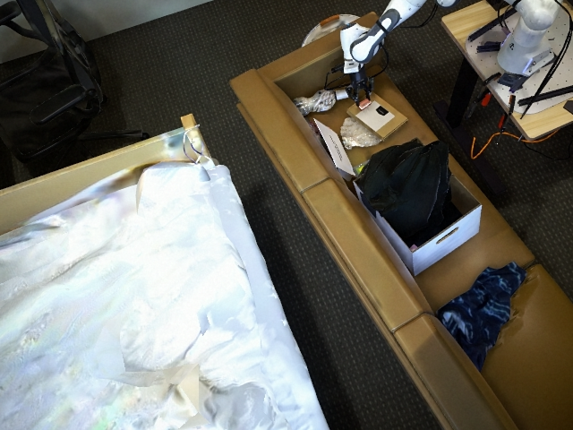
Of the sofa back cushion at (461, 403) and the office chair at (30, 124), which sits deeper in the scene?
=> office chair
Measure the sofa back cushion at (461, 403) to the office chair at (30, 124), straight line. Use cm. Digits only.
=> 228
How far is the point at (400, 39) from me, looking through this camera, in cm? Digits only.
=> 323
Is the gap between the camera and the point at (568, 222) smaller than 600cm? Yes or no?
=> yes
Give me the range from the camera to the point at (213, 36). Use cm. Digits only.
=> 336
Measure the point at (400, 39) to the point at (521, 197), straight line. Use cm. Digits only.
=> 118
